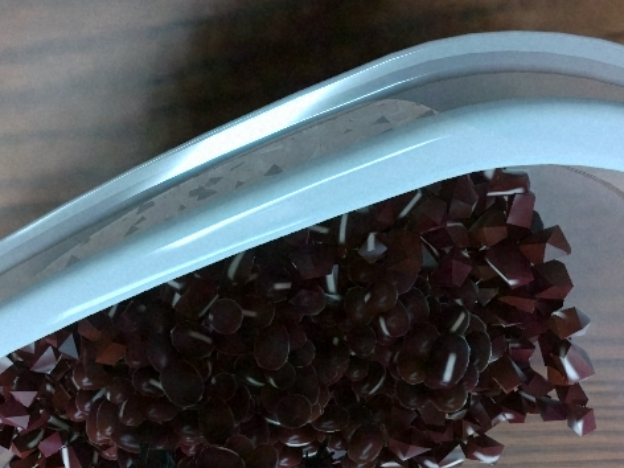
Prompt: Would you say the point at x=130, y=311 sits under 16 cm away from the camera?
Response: Yes

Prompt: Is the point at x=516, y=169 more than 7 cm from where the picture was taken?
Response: Yes

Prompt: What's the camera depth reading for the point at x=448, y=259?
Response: Roughly 10.2 cm

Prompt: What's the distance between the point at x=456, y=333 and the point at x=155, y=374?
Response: Roughly 5.9 cm

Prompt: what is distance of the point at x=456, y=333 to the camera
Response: Roughly 10.1 cm

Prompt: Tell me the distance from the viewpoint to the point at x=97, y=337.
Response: Roughly 9.9 cm

